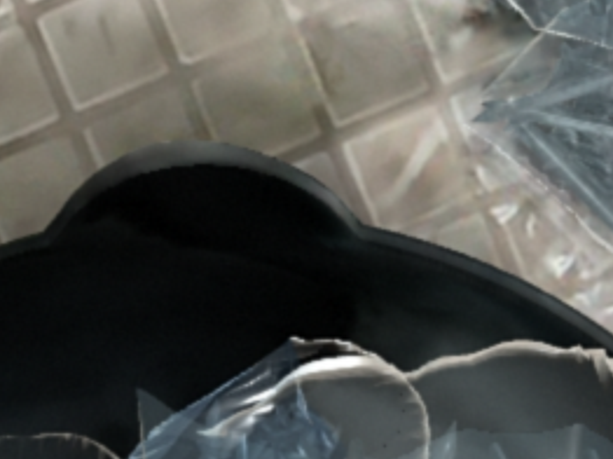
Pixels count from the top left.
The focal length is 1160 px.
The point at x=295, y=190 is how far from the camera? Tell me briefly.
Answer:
I'd say 7 inches.
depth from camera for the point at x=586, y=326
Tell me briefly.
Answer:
That's 7 inches.
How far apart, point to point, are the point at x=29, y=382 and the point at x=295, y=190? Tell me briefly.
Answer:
3 inches or so.
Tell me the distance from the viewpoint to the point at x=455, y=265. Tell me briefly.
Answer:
Depth: 7 inches.
